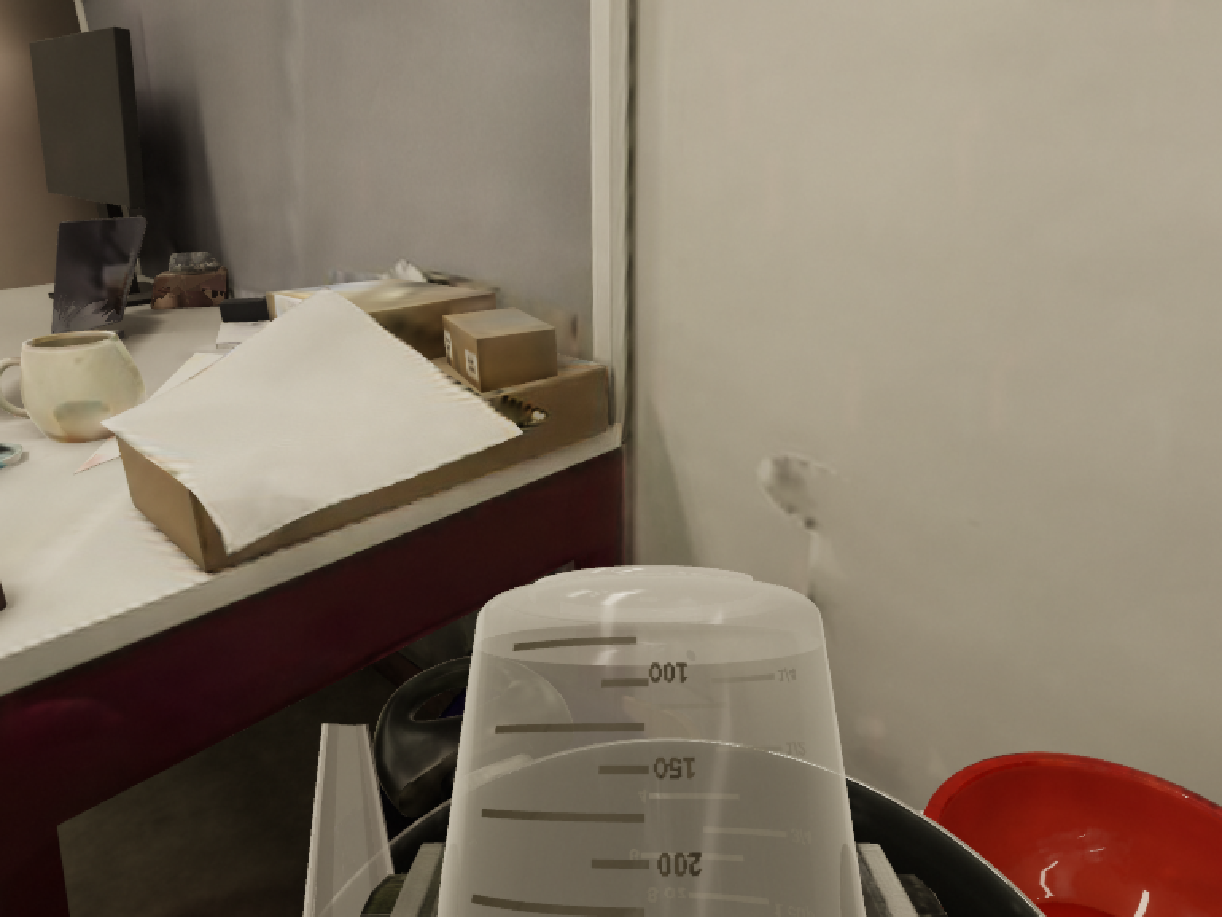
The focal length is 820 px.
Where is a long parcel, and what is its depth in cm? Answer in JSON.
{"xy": [274, 448], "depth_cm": 65.0}
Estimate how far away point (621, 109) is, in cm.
84.6
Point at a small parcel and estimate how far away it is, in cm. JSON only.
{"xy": [516, 336], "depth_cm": 82.7}
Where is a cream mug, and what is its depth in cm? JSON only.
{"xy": [80, 397], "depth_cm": 88.2}
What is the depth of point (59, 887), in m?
0.618
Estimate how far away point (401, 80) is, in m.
1.053
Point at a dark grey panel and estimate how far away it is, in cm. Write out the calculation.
Pixel: (94, 269)
Opposite edges: (95, 327), (102, 218)
Size in the image = √((102 − 95)² + (327 − 218)²) = 109 px
Real size ≈ 17.7 cm
Distance from the camera = focal length × real size / size in the image = 820 × 17.7 / 109 = 133.2 cm
